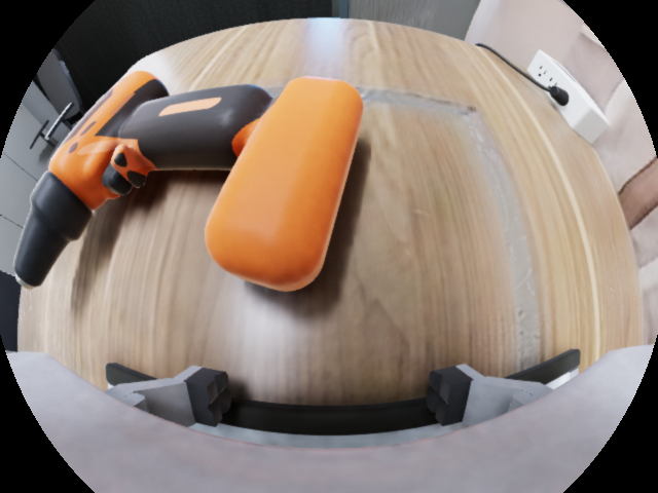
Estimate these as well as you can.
Could you estimate how far pixel (344, 161) is from the camera? Round it. Say it as you would aloud.
eight centimetres
So how far away from us is pixel (475, 79) in this picture? Round it. Say it as you would aloud.
seventeen centimetres
Measured from the camera, is pixel (216, 90) farther than pixel (405, 39)? True or false?
false
Is pixel (379, 437) in front of pixel (107, 268), as seen from the camera? True or false?
true
What's the depth of pixel (265, 443) in this frame? Round it. Say it as you would aloud.
seven centimetres
distance from pixel (265, 443) to pixel (216, 90)? Round it. Say it as you would aloud.
sixteen centimetres
Pixel (405, 39) is how far from pixel (107, 268)? Round it. Say it as you would aloud.
thirty-six centimetres
What's the length of the vector from pixel (379, 437) to pixel (344, 161)? Round it. Say it as you would aloud.
eleven centimetres
